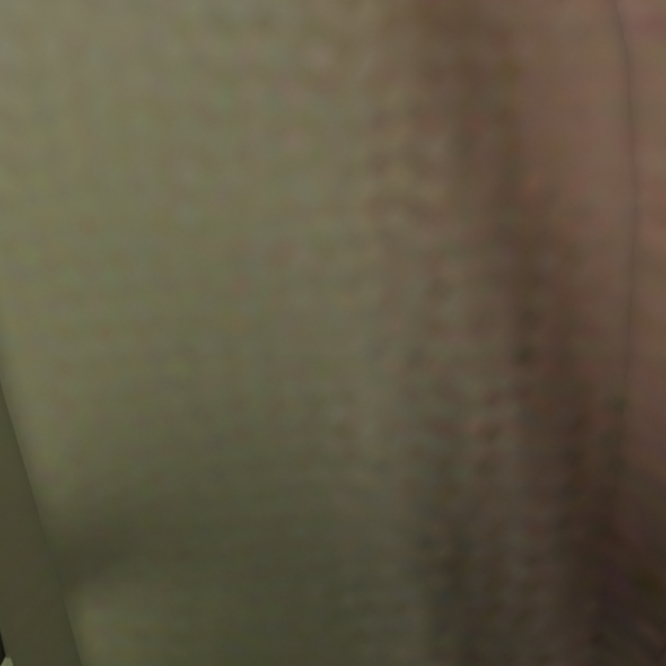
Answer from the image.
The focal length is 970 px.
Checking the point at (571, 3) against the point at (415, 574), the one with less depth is the point at (571, 3).
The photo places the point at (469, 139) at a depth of 8 cm.
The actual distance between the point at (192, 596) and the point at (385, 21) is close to 6 cm.
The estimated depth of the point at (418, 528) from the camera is 10 cm.
